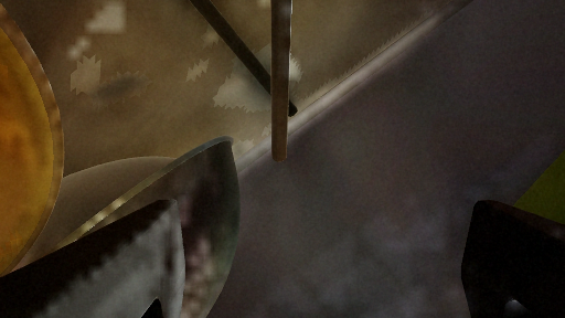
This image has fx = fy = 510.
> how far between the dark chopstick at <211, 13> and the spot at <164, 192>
81mm.
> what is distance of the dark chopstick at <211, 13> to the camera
212mm.
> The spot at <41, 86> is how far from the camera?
126mm.
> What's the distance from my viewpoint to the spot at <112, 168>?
212mm.
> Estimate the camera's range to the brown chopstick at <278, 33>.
152mm.
